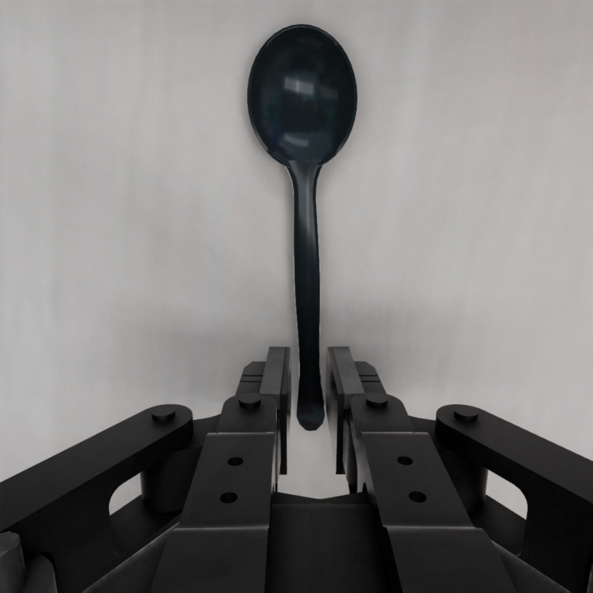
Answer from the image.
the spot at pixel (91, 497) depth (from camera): 8.1 centimeters
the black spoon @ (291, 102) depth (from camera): 13.3 centimeters
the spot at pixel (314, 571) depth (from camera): 6.3 centimeters
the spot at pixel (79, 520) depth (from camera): 8.0 centimeters
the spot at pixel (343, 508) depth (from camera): 7.5 centimeters
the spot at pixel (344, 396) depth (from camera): 11.5 centimeters
